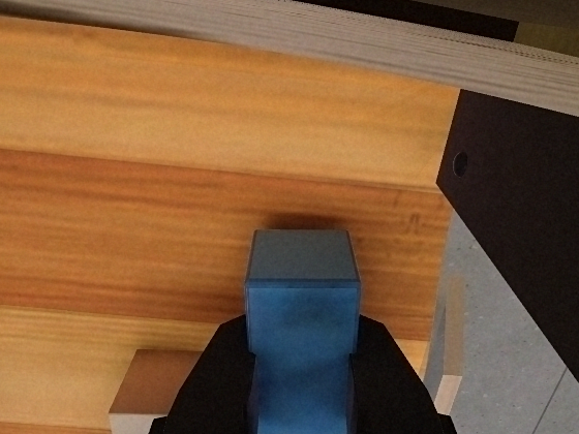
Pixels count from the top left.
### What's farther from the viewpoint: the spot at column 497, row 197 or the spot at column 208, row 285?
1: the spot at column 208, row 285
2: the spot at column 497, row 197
1

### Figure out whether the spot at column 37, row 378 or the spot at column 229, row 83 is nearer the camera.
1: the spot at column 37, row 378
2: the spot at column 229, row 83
2

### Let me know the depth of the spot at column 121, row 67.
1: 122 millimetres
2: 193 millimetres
1

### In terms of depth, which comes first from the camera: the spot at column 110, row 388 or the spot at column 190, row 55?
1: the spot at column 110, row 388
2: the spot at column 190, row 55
2

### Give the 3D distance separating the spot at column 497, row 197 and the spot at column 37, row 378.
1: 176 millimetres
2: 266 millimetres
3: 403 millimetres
1

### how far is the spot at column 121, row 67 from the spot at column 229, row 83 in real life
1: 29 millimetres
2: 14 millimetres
1

